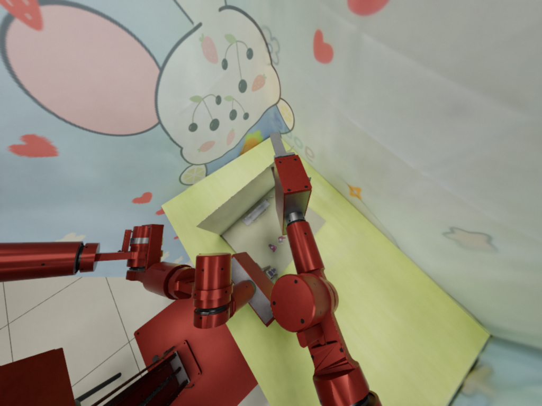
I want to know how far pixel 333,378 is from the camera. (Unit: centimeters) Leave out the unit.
15.9
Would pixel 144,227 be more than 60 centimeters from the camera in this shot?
no
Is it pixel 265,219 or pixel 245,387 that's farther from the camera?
pixel 245,387
